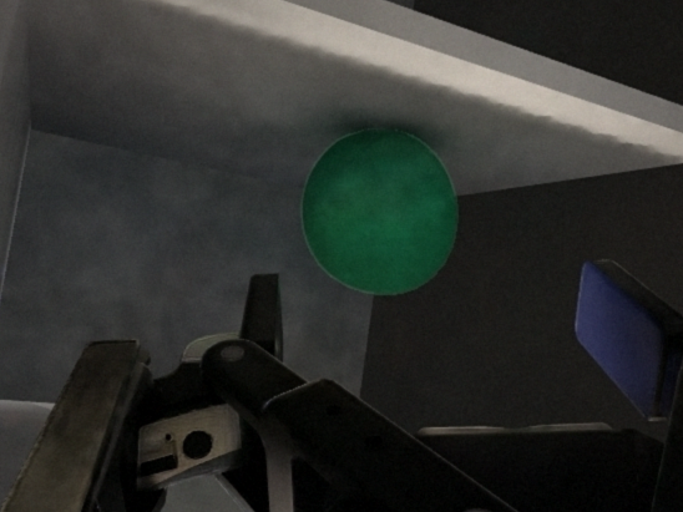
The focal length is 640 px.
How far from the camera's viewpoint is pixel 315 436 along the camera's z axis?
87 millimetres

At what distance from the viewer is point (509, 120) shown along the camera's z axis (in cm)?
23.1

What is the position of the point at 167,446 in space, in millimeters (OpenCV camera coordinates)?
(-30, 33, 109)

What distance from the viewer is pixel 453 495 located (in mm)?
77

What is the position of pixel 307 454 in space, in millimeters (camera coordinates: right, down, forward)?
(-5, 28, 89)

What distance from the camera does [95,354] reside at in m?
0.107

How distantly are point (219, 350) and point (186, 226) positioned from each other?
0.956 ft

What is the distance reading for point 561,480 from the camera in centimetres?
8.8

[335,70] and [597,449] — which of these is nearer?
[597,449]

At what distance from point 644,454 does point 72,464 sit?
0.079 m

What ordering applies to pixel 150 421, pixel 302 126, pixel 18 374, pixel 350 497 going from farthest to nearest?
pixel 18 374 → pixel 302 126 → pixel 150 421 → pixel 350 497

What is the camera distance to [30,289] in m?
0.355

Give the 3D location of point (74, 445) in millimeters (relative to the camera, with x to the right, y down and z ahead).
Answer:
(-37, 26, 85)

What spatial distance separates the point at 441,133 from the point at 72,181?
22.5 centimetres

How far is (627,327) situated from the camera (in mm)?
144

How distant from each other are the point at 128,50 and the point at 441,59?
0.102 m

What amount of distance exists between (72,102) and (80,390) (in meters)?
0.223

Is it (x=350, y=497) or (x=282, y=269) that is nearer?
(x=350, y=497)

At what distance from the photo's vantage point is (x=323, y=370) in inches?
17.23

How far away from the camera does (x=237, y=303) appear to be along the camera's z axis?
1.347 feet

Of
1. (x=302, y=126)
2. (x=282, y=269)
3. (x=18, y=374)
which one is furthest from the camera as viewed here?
(x=282, y=269)

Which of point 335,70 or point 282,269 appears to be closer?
point 335,70

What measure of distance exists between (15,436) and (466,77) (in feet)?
0.811
